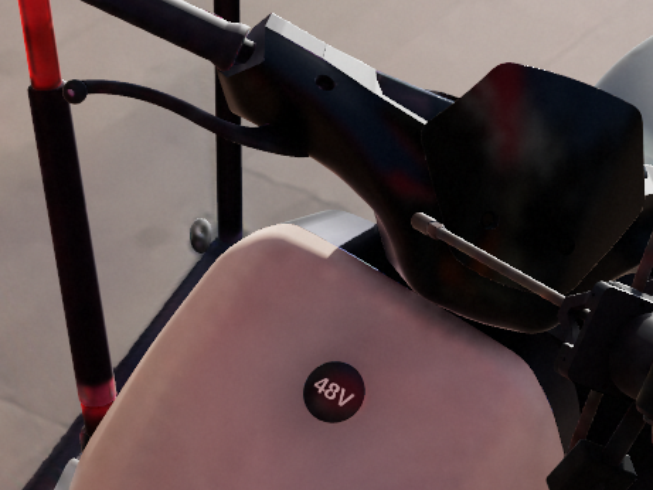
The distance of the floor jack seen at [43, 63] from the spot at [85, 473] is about 0.87 m.
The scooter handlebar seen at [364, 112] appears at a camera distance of 2.45 m.
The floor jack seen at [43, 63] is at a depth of 3.37 m.
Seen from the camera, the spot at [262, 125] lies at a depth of 2.49 m.
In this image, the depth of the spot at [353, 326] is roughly 2.50 m.
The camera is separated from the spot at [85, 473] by 2.59 m.
